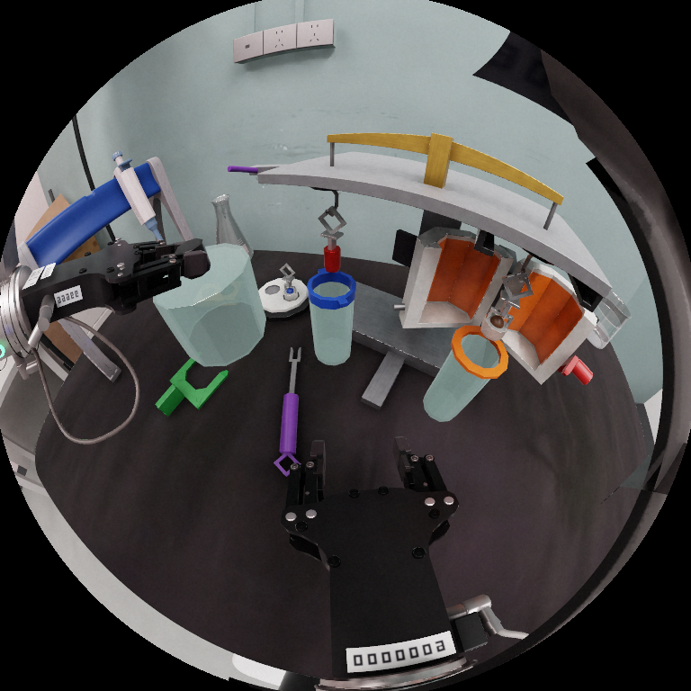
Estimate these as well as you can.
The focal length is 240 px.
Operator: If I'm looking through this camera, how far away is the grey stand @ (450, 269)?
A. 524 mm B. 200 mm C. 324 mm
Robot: B
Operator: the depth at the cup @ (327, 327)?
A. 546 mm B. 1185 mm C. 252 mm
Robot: C
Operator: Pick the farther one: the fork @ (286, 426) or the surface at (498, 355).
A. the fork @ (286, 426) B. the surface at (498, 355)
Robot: A
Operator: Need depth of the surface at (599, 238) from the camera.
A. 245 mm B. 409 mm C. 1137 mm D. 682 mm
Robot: B
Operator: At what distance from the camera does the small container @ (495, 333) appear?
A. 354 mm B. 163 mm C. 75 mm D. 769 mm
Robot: B
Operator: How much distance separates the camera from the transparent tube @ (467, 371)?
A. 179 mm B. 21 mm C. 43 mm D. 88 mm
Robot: A
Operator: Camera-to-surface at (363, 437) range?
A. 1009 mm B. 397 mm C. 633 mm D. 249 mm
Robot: D
